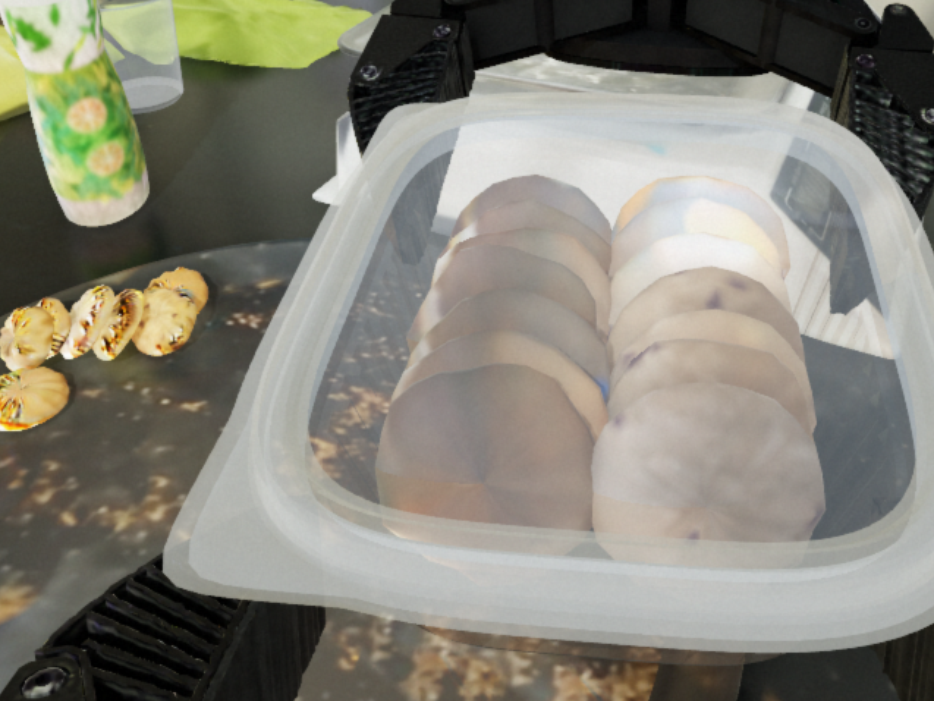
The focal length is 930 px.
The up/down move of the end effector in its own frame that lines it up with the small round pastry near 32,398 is 0.086m down.
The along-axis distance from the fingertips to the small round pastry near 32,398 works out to 0.239m.
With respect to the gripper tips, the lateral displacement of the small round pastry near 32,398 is 0.248m to the left.
